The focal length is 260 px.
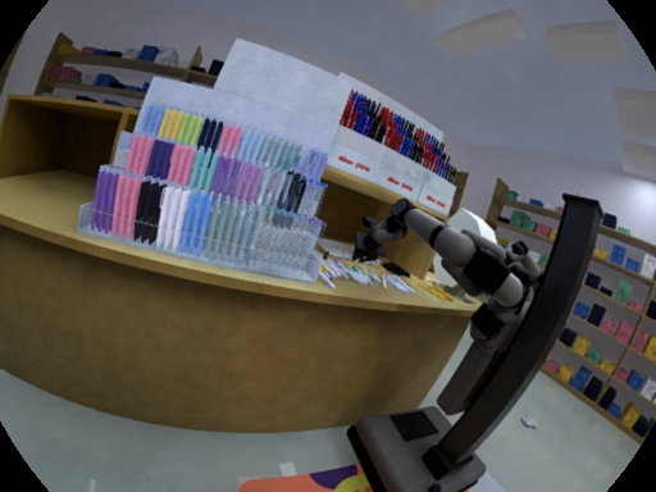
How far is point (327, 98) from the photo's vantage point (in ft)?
2.40

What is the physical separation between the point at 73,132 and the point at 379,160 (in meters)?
1.56

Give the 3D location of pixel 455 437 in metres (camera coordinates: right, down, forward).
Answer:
(0.437, 0.657, 0.629)

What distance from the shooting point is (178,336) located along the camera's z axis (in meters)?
0.60

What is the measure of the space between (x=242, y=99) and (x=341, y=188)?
0.87 meters

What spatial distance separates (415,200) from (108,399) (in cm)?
142.5

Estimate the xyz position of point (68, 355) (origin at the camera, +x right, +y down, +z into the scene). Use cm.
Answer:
(-84.1, 35.5, 46.5)

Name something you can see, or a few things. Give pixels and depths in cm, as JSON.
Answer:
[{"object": "clear acrylic pen organizer", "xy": [199, 159], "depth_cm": 53.0}, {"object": "white display box", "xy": [365, 144], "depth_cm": 85.4}]

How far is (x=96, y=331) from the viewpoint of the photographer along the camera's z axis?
19.62 inches

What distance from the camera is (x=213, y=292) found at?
0.61 metres

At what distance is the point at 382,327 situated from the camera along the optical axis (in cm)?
86.7

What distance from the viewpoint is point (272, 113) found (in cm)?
68.8

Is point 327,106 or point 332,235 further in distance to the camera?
point 332,235

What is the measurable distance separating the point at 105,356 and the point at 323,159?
91.9 centimetres

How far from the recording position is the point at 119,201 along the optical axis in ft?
1.44

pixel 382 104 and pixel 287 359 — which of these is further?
pixel 382 104

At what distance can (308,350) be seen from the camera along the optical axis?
777 mm
